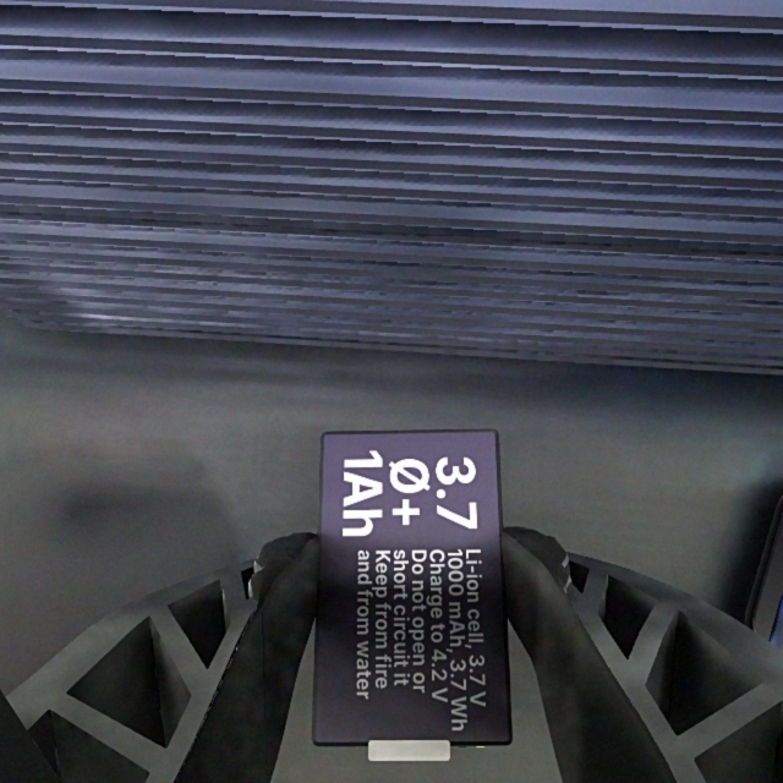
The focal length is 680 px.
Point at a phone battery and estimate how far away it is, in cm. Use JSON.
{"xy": [400, 542], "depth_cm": 11.7}
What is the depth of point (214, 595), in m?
0.093
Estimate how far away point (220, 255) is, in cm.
16.8
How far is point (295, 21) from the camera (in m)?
0.096
